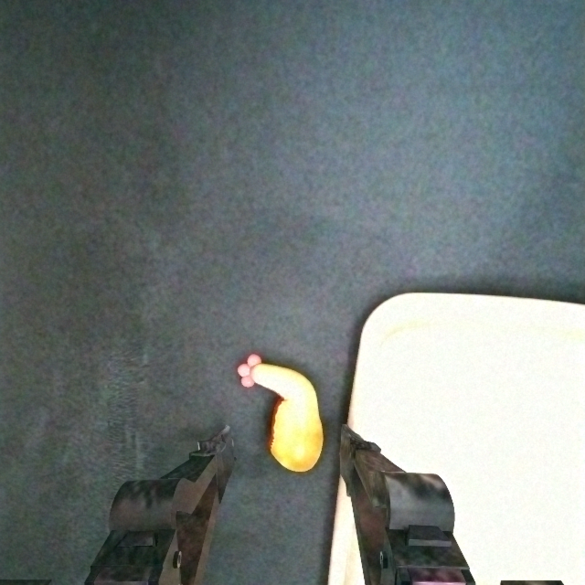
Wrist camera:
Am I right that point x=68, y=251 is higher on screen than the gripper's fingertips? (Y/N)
Y
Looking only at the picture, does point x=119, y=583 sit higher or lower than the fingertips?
lower
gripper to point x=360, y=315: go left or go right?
right
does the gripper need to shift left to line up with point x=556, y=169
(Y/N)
N
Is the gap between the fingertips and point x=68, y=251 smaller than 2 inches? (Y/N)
N
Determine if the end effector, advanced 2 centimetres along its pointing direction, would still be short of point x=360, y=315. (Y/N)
N
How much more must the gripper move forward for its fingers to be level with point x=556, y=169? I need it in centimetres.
around 0.7 centimetres
